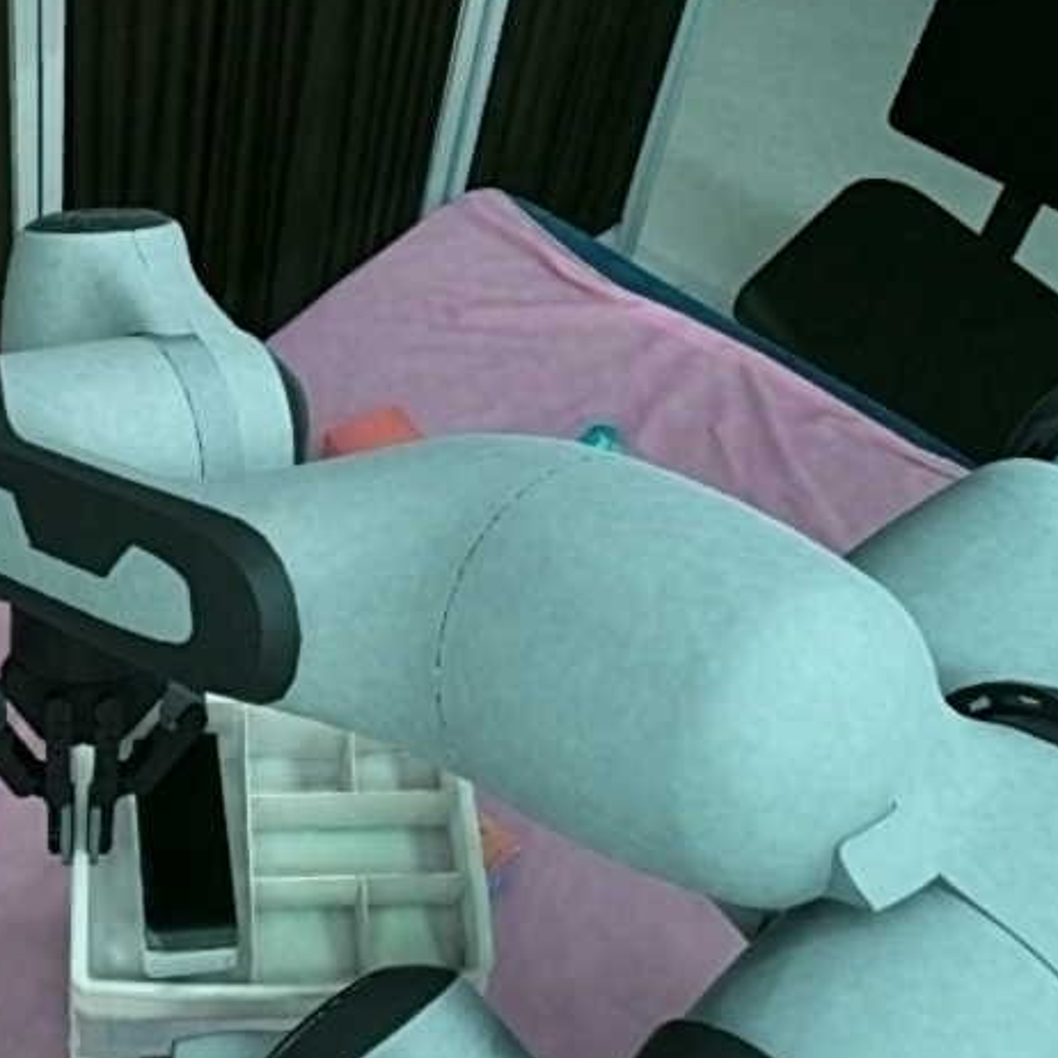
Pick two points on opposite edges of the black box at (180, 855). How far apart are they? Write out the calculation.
Actual size ≈ 4.9 cm
Opposite edges: (135, 860), (228, 850)
Apparent size = √((228 − 135)² + (860 − 850)²) = 94 px
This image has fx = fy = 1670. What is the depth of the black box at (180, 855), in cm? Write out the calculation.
Depth = focal length × actual size / apparent size = 1670 × 4.9 / 94 = 87.1 cm
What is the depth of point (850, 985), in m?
0.395
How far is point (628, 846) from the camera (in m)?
0.435
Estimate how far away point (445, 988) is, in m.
0.686
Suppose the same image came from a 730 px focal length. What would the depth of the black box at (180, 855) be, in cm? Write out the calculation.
Depth = focal length × actual size / apparent size = 730 × 4.9 / 94 = 38.1 cm
